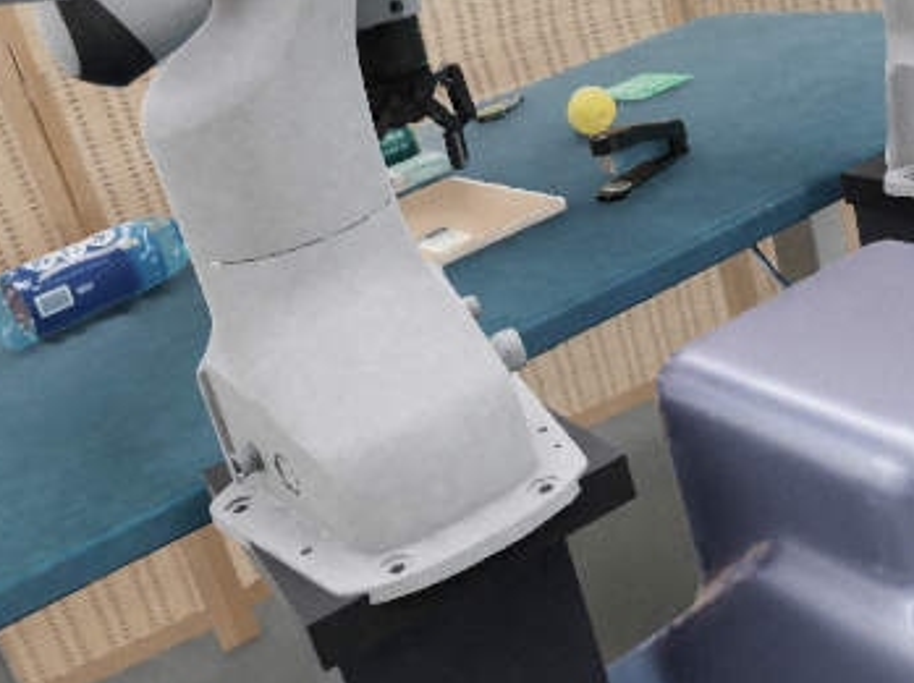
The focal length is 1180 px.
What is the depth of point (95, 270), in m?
1.089
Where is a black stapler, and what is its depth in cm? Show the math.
Pixel: (640, 142)
Edge pixels: (634, 123), (644, 185)
Span in the image = √((644 − 634)² + (185 − 123)²) = 63 px
Real span ≈ 5.6 cm
Distance = focal length × real span / span in the image = 1180 × 5.6 / 63 = 104.9 cm
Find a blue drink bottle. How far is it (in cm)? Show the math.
Pixel: (30, 297)
Edge pixels: (70, 246), (99, 310)
Span in the image = √((99 − 70)² + (310 − 246)²) = 70 px
Real span ≈ 6.5 cm
Distance = focal length × real span / span in the image = 1180 × 6.5 / 70 = 109.6 cm
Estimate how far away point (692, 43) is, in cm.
159.0
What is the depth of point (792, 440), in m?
0.566
